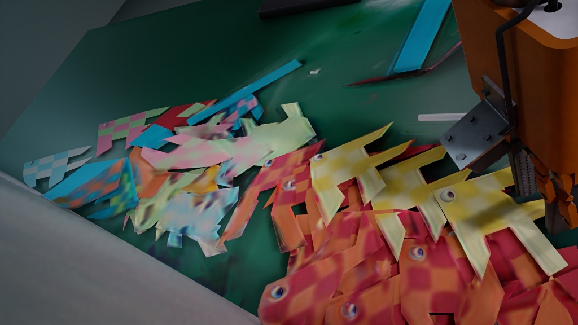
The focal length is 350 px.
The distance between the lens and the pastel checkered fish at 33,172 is 806mm.
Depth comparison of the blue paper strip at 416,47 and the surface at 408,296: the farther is the blue paper strip at 416,47.
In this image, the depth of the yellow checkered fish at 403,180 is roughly 336mm.
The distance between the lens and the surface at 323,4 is 571mm.
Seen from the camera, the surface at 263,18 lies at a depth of 654mm.
